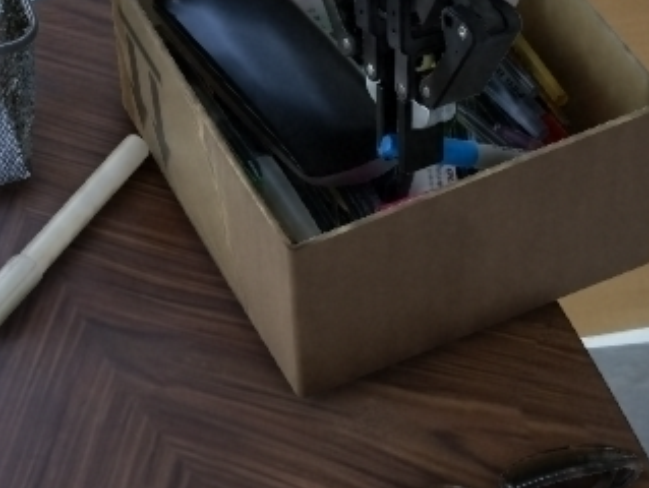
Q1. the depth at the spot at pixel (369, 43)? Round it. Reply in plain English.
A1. The estimated depth of the spot at pixel (369, 43) from the camera is 45 inches.

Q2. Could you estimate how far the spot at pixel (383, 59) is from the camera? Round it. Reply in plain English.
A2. The camera sees the spot at pixel (383, 59) at a depth of 45 inches.

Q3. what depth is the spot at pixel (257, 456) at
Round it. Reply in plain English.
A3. Seen from the camera, the spot at pixel (257, 456) lies at a depth of 47 inches.

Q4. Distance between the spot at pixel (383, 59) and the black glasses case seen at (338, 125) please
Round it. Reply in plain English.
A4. Going straight from the spot at pixel (383, 59) to the black glasses case seen at (338, 125) covers 3 inches.

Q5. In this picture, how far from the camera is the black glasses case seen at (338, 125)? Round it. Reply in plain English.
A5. The black glasses case seen at (338, 125) lies at roughly 48 inches from the camera.

